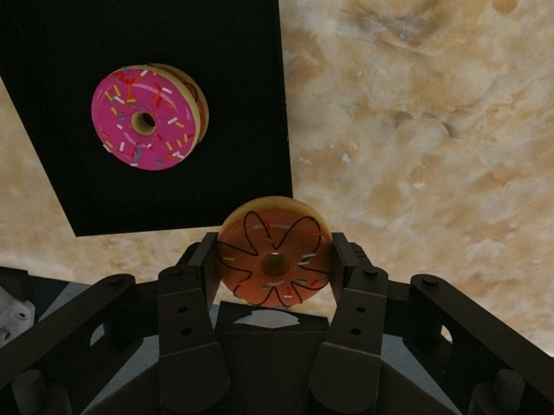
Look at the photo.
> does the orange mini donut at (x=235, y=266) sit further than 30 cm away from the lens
no
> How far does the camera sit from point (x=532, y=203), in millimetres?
406 mm
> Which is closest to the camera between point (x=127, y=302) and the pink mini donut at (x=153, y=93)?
point (x=127, y=302)
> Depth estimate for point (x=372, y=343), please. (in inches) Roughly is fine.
3 in
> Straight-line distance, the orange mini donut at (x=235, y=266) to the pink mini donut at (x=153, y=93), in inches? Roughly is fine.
4 in
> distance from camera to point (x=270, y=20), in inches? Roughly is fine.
7 in
